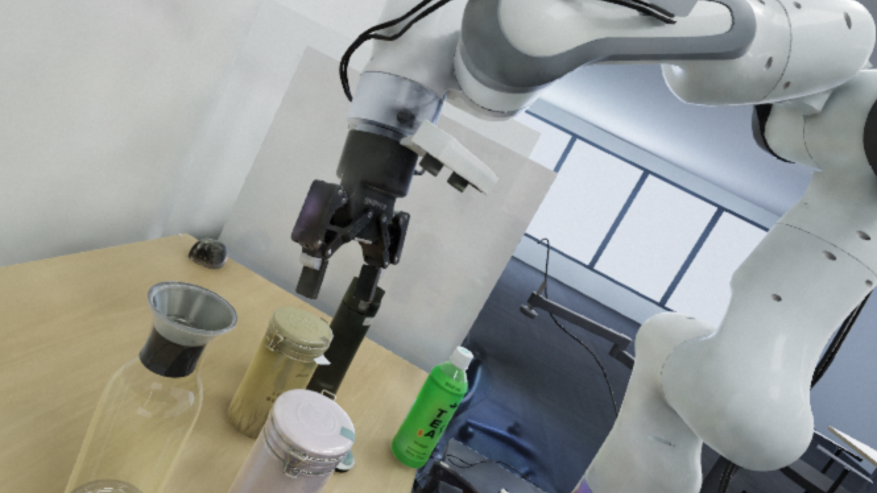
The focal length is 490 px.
Operator: wondering how long the green tea bottle located at (430, 411) is
[a] 0.110 meters
[b] 0.296 meters
[c] 0.067 meters
[d] 0.181 meters
Robot: d
Operator: narrower than 0.03 meters, the green tea bottle located at (430, 411)?
[a] No
[b] Yes
Robot: a
Operator: how far is the green tea bottle located at (430, 411) from the olive green canister located at (277, 365) in real life
[a] 0.150 meters
[b] 0.455 meters
[c] 0.262 meters
[d] 0.792 meters
Robot: c
